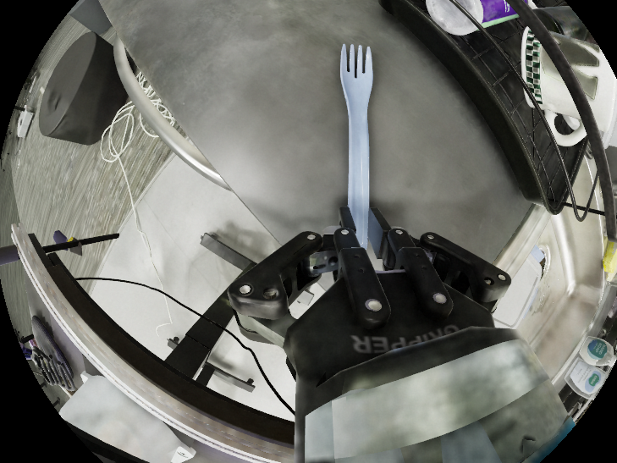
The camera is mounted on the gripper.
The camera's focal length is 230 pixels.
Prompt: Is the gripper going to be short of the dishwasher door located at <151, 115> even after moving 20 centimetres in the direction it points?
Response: No.

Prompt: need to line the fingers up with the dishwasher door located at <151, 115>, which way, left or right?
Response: left

